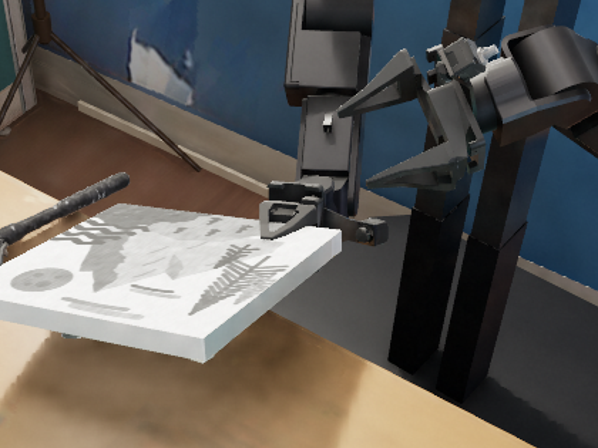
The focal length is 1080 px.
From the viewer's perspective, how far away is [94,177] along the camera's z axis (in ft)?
8.384

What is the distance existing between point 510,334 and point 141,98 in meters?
1.119

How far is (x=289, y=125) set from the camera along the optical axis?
237.9cm

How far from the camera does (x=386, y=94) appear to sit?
3.300ft

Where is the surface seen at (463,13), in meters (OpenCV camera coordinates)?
(0.202, -0.262, 1.395)

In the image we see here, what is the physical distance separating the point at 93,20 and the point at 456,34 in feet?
4.392

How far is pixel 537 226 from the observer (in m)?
2.162

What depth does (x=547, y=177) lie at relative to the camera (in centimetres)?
208.1

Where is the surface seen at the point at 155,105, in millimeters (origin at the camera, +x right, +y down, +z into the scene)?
(-343, -284, 2587)

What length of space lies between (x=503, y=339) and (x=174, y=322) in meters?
1.047

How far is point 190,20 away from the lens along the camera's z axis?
236.3 centimetres

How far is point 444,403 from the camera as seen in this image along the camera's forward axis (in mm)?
1178

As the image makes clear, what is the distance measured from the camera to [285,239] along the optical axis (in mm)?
1180

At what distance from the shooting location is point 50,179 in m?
2.541

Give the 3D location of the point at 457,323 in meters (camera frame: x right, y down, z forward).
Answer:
(0.242, 0.154, 1.707)
